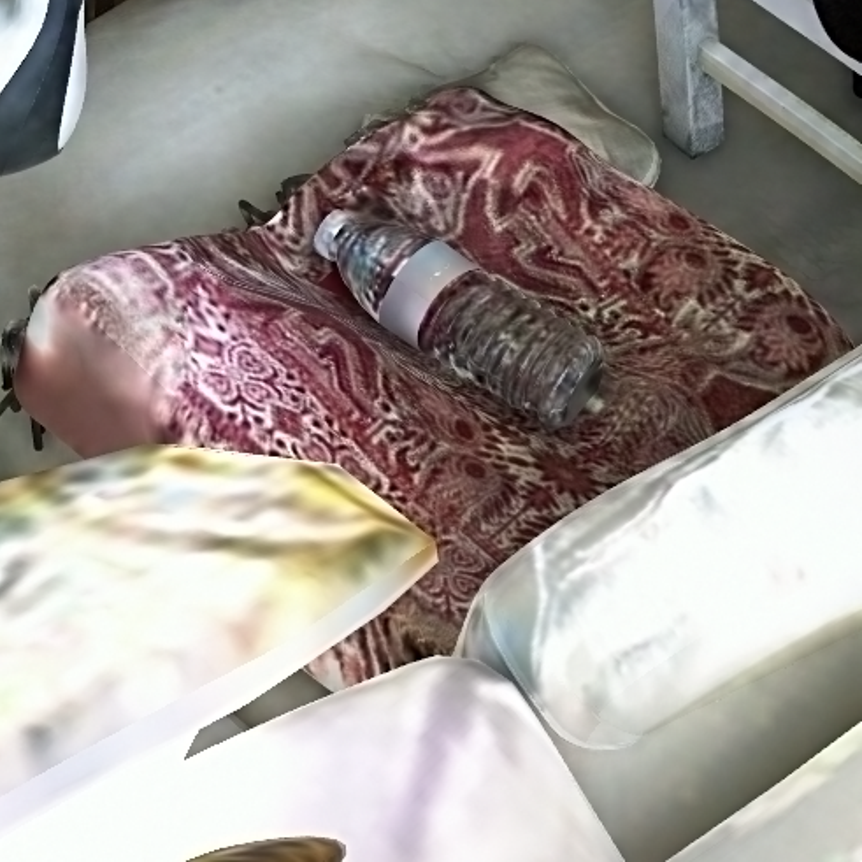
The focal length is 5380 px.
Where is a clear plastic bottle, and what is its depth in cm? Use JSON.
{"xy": [510, 325], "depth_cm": 319.6}
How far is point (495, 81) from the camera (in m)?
3.450
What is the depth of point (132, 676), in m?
2.590
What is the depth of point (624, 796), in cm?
279.2
